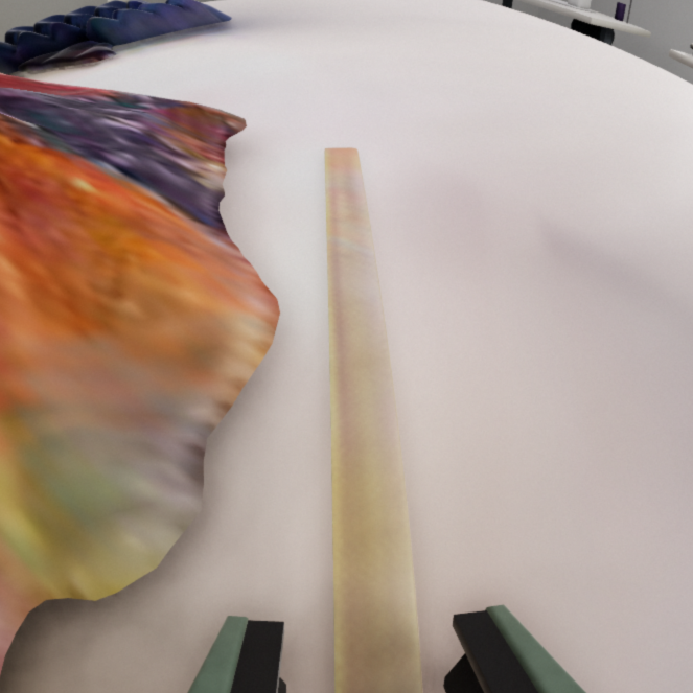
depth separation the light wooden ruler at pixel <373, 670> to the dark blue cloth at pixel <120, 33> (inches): 17.8
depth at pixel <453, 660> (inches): 4.0
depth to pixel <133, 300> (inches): 5.2
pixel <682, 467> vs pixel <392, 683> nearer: pixel <392, 683>
